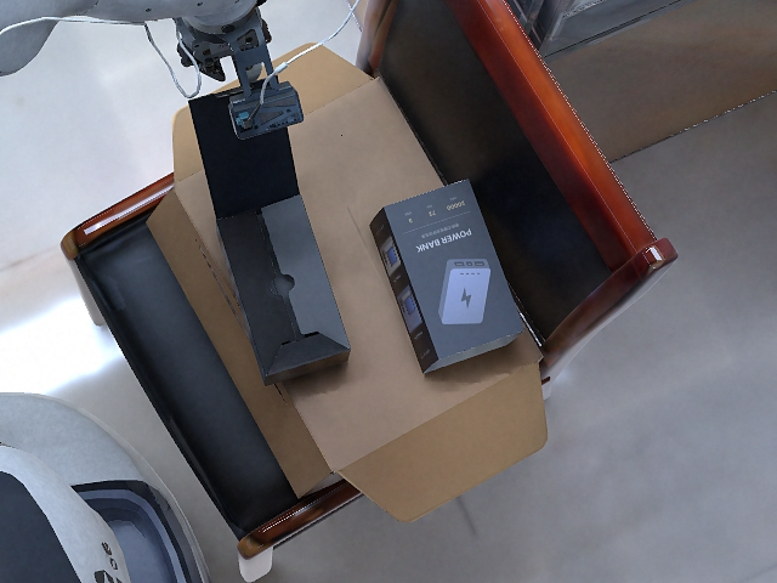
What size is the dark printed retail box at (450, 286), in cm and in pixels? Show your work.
Physical size ≈ 19.0 cm
Endpoints: (417, 195), (475, 355)
Size in pixels = √((475 − 417)² + (355 − 195)²) = 170 px
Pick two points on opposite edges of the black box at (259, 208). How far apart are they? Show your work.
Physical size ≈ 31.5 cm
Endpoints: (225, 89), (307, 372)
Size in pixels = √((307 − 225)² + (372 − 89)²) = 295 px
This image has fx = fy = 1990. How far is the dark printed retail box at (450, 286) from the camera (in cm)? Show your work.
Distance = focal length × physical size ÷ size in pixels = 1990 × 19.0 ÷ 170 = 222.4 cm
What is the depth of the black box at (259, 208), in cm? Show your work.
Distance = focal length × physical size ÷ size in pixels = 1990 × 31.5 ÷ 295 = 212.5 cm
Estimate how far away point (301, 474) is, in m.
2.210
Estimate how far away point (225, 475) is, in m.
2.251
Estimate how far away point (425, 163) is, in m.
2.233
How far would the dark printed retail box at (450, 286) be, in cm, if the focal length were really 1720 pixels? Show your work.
Distance = focal length × physical size ÷ size in pixels = 1720 × 19.0 ÷ 170 = 192.2 cm
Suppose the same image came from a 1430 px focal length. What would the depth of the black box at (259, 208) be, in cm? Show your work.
Distance = focal length × physical size ÷ size in pixels = 1430 × 31.5 ÷ 295 = 152.7 cm
